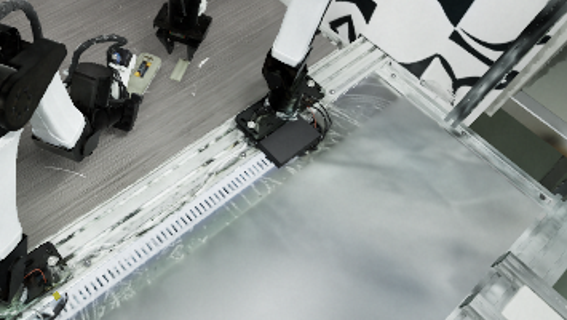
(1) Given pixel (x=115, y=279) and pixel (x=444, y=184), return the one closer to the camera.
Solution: pixel (x=115, y=279)
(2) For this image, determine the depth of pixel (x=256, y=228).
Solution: 86.5cm
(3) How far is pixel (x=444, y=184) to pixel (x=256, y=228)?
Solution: 39.0cm
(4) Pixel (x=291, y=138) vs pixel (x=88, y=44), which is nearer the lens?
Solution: pixel (x=88, y=44)
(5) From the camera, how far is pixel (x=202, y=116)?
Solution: 96.7cm
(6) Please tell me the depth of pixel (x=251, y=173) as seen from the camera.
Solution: 92.2cm
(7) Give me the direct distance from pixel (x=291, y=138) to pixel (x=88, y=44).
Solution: 42.9cm
